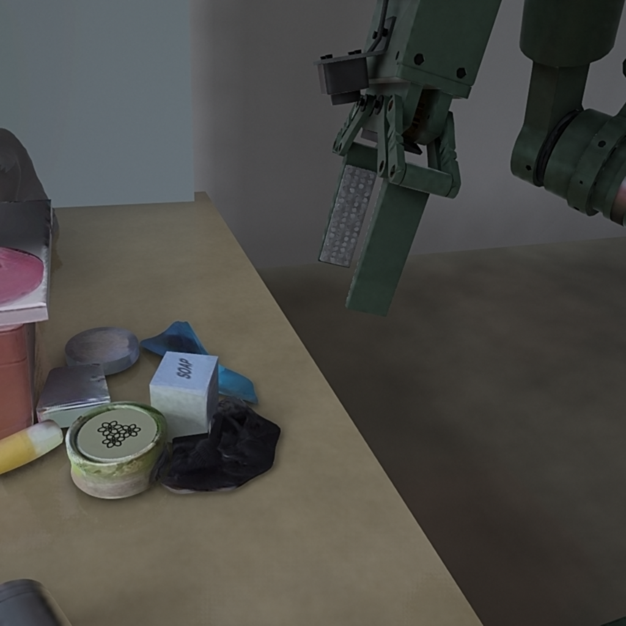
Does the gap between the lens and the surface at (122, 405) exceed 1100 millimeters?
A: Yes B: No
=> B
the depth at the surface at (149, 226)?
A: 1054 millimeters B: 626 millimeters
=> A
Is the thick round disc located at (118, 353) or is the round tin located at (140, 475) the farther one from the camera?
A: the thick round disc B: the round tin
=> A
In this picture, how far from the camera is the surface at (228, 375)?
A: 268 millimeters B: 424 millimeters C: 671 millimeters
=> C
